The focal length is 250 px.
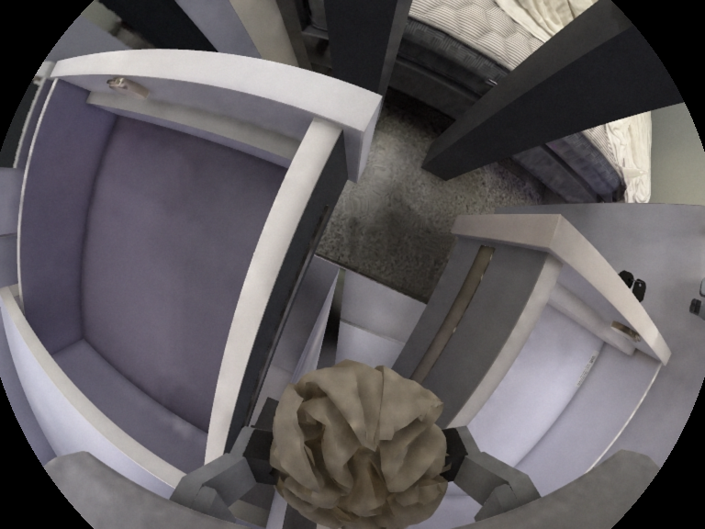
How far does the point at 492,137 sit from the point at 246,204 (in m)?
0.641

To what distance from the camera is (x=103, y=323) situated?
10.75 inches

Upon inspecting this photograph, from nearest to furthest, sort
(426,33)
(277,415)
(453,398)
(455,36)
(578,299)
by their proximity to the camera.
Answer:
(277,415) → (453,398) → (578,299) → (455,36) → (426,33)

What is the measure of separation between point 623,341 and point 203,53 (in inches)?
21.71

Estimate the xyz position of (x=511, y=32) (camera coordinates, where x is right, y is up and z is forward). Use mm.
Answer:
(470, 684, 419)

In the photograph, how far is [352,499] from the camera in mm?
61

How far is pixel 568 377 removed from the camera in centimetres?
29.2

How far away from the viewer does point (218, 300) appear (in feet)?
0.865

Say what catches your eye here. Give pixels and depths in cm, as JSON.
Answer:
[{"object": "beige cloth", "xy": [368, 437], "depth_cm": 5.7}]

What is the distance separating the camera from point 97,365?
0.868 ft

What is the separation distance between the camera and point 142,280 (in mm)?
260

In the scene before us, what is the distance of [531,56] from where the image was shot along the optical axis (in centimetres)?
31.7

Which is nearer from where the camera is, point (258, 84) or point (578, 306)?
point (258, 84)

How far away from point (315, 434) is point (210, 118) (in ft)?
0.745

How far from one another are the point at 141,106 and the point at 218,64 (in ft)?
0.524

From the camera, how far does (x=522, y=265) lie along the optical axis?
145mm

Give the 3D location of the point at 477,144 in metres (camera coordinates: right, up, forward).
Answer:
(0.374, 0.357, 0.639)
